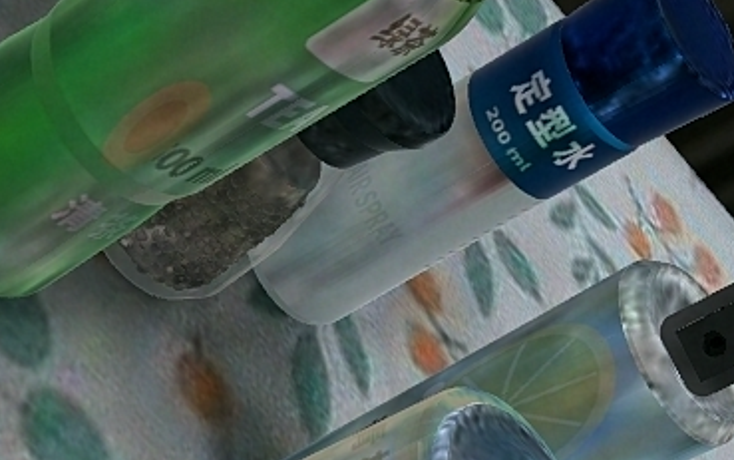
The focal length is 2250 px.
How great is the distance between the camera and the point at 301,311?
0.73 meters

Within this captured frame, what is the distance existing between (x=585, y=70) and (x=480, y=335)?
18.9 cm

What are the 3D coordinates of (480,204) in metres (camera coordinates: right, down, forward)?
(0.035, -0.008, 0.697)

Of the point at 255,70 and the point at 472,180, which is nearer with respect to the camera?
the point at 255,70

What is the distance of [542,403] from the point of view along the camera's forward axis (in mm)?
604

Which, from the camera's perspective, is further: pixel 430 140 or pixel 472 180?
pixel 472 180

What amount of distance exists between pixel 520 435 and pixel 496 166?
0.24m

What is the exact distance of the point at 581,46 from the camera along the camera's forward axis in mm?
669

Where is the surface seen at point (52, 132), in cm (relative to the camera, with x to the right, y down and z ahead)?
(-8.0, -2.5, 57.9)

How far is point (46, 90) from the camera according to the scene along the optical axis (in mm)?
577

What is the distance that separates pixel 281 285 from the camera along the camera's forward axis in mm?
730

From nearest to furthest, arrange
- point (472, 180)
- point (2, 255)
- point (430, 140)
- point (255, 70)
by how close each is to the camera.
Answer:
point (255, 70), point (2, 255), point (430, 140), point (472, 180)

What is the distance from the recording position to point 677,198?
1.04m

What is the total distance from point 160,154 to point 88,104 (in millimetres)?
22

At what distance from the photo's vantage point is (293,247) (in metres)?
0.72

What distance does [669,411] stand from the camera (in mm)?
589

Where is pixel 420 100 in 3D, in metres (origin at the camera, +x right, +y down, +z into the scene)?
(0.015, -0.037, 0.641)

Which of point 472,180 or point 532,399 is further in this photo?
point 472,180

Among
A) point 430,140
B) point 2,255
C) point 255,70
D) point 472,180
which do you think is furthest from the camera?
point 472,180

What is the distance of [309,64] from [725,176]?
95.2 centimetres

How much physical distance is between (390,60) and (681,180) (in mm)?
519

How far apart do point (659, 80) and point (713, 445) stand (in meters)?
0.12

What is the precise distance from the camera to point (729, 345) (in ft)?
1.77
